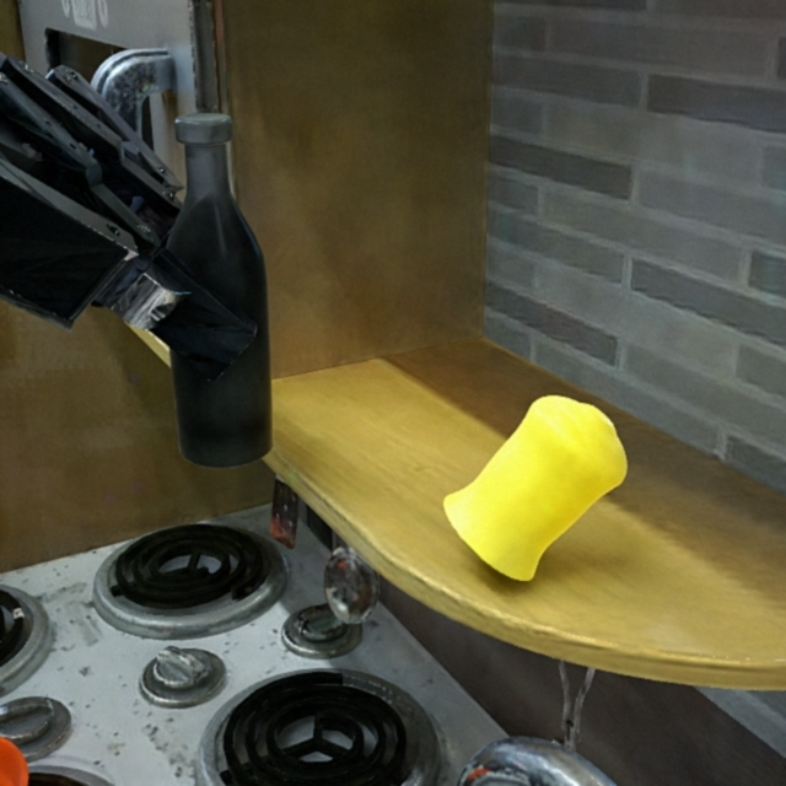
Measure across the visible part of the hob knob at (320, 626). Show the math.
True size ≈ 2.8 cm
Opposite edges: (304, 610), (334, 640)
Size in the image = sqrt((334 - 304)^2 + (640 - 610)^2) = 42 px
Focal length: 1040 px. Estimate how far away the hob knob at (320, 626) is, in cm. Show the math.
Distance from the camera = focal length * true size / size in the image = 1040 * 2.8 / 42 = 69.3 cm
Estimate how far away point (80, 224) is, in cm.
26.7
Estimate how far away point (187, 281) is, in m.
0.30
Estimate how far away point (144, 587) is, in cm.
70.9
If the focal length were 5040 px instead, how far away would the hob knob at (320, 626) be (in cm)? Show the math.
Distance from the camera = focal length * true size / size in the image = 5040 * 2.8 / 42 = 336.0 cm
